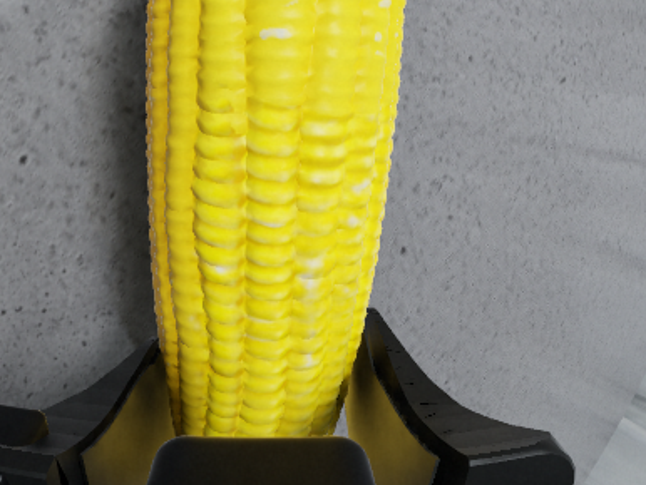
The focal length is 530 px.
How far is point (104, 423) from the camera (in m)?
0.07
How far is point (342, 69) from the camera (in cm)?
8.0
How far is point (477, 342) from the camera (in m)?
0.24
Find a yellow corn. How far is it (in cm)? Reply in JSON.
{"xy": [310, 86], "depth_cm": 8.1}
